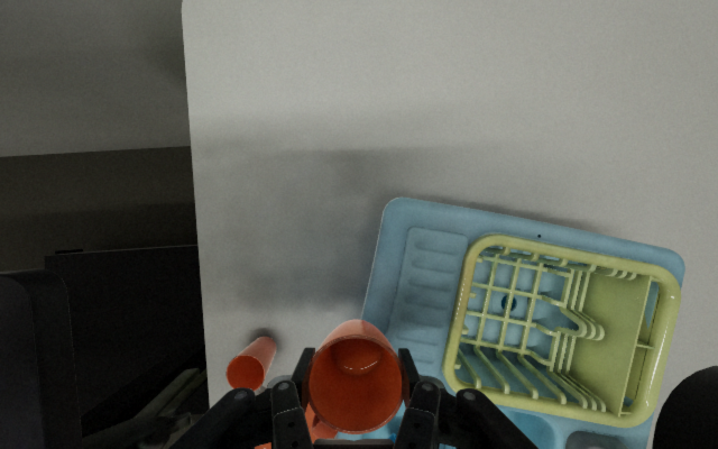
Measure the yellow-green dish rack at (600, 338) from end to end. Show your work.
True size ~ 18.4 cm
Edge pixels: (453, 309), (668, 353)
Size in pixels = sqrt((668 - 453)**2 + (353 - 309)**2) = 219 px
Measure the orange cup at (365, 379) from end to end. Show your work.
True size ~ 5.6 cm
Edge pixels: (308, 379), (403, 379)
Size in pixels = 403 - 308 = 95 px
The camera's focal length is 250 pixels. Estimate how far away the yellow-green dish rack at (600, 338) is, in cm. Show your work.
Distance from the camera = focal length * true size / size in pixels = 250 * 18.4 / 219 = 21.0 cm
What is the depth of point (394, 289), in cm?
21.2
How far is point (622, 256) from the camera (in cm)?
21.3
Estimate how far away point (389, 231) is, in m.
0.211
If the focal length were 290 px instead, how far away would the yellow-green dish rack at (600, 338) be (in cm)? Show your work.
Distance from the camera = focal length * true size / size in pixels = 290 * 18.4 / 219 = 24.4 cm
